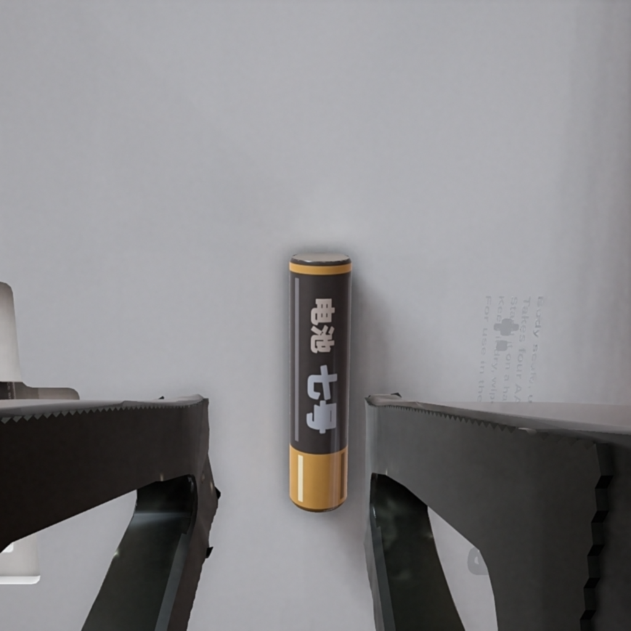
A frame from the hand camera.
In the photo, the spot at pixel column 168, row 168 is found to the left of the gripper.
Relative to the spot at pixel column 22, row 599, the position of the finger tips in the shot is higher.
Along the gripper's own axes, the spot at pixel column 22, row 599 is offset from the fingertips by 2.1 in to the left, 1.7 in down and 0.9 in forward.
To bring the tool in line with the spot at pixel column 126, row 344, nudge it left.
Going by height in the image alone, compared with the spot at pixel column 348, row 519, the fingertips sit higher.
